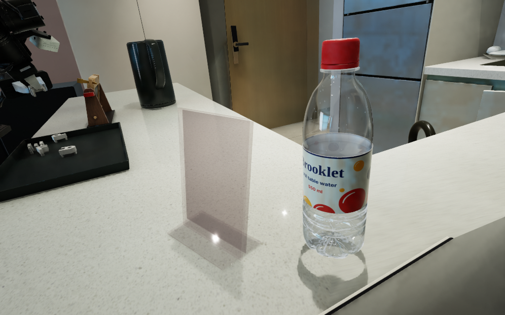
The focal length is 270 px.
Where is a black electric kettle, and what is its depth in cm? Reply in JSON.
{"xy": [152, 88], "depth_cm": 101.0}
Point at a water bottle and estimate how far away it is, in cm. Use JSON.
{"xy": [334, 183], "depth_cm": 23.9}
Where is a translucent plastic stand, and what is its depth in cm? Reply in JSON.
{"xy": [204, 136], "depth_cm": 27.6}
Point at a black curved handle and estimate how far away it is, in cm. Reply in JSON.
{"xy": [413, 135], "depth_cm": 69.0}
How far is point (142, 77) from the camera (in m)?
0.994
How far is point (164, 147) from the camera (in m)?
0.633
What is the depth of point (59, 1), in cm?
202.4
